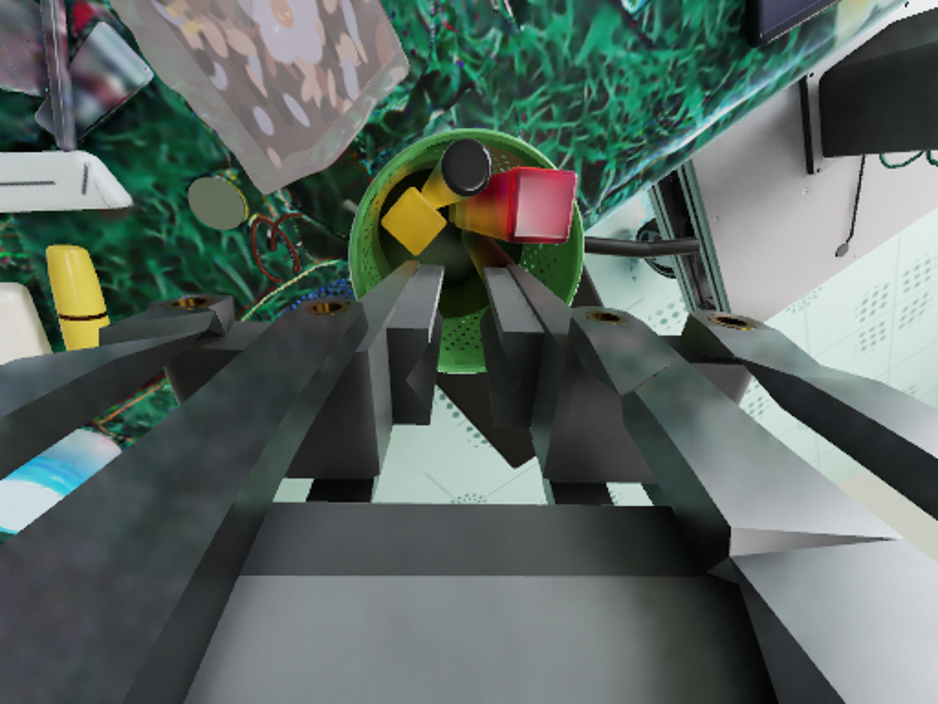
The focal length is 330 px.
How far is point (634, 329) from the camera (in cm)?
4.5
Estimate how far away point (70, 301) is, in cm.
17.1
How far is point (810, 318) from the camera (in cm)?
134.9
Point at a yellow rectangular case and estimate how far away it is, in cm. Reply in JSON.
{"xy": [420, 219], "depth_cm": 12.9}
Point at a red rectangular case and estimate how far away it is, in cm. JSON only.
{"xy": [495, 211], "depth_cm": 10.2}
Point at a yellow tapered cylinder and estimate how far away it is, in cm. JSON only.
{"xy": [74, 266], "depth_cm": 16.7}
